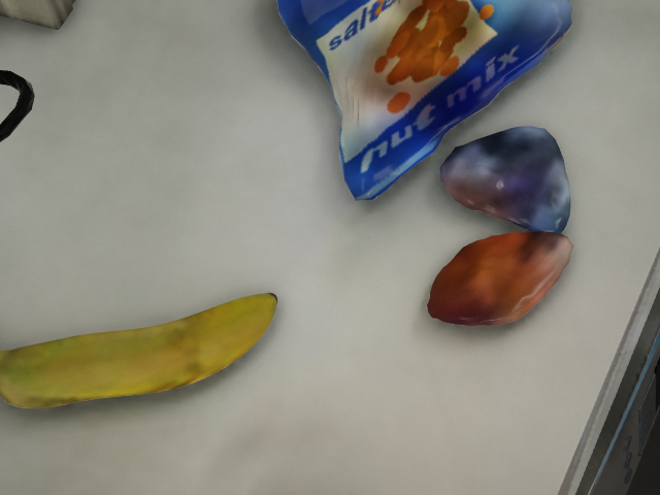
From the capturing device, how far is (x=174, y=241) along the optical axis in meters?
0.97

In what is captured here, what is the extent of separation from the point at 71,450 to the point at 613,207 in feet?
1.09

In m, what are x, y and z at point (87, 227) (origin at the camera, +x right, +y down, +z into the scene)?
(-0.145, -0.012, 0.987)

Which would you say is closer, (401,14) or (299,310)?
(299,310)

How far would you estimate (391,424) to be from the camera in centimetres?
87.7

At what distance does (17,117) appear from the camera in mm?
631

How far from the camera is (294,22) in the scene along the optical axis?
3.361 ft

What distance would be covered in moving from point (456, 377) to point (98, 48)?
348mm

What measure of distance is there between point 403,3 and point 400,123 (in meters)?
0.09

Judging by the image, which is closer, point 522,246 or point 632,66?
point 522,246

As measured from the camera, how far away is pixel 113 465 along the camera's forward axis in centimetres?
88.9

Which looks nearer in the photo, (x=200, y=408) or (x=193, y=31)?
(x=200, y=408)

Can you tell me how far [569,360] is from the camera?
882 millimetres

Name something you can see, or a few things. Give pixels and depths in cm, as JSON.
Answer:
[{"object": "banana", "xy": [62, 375], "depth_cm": 88.8}]

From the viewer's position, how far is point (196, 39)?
1061 mm

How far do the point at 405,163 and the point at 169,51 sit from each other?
0.20 m

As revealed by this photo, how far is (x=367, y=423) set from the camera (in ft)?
2.88

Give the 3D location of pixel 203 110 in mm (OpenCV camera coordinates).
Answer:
(-79, -85, 1025)
